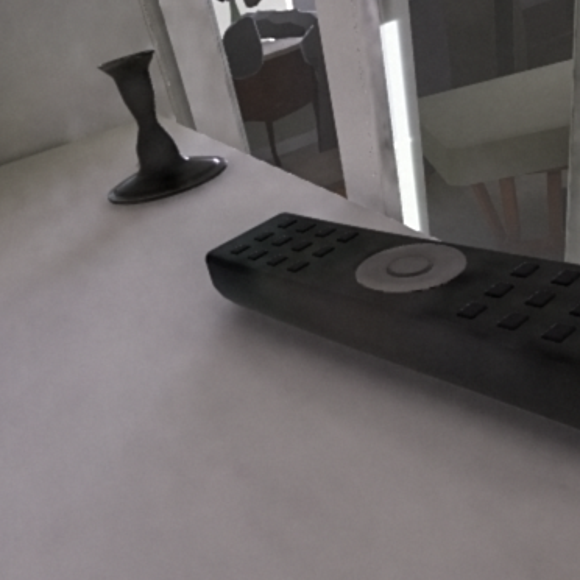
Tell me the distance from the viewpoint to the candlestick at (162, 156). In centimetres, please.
46.8
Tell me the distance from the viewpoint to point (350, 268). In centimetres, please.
21.0
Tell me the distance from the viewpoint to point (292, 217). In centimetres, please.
26.8
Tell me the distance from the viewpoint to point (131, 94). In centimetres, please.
45.2
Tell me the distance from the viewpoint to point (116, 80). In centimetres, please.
45.1
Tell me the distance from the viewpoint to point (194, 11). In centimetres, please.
73.3
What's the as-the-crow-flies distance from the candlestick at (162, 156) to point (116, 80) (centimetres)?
5.9
